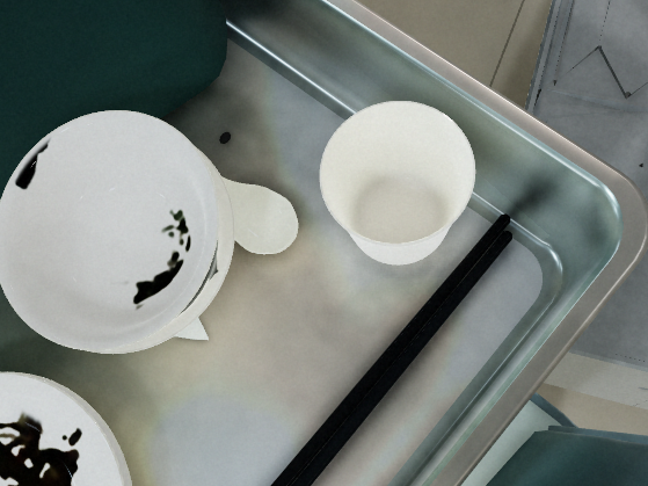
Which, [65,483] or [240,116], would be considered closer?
[65,483]

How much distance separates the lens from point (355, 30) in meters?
0.43

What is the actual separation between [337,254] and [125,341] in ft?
0.41

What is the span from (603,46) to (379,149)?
1.060ft

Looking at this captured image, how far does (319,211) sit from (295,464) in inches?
5.21

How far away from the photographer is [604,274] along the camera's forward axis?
380mm

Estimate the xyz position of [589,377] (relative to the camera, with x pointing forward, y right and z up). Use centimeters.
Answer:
(70.8, 20.8, -10.7)

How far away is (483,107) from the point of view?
1.333ft

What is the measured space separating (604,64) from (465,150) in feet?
1.10

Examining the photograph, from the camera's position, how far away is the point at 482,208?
1.496 ft

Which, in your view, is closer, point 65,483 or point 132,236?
point 65,483

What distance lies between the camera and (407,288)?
44.9 centimetres

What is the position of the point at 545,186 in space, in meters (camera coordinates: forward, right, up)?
(0.416, 0.101, 0.026)

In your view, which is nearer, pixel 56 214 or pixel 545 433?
pixel 545 433

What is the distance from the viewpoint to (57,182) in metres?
0.44

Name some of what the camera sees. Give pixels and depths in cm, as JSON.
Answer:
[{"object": "white bowl", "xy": [81, 273], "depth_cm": 44.2}, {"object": "white cup", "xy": [392, 185], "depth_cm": 45.8}]

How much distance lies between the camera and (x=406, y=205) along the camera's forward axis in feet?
1.49

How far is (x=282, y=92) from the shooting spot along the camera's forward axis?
1.591 ft
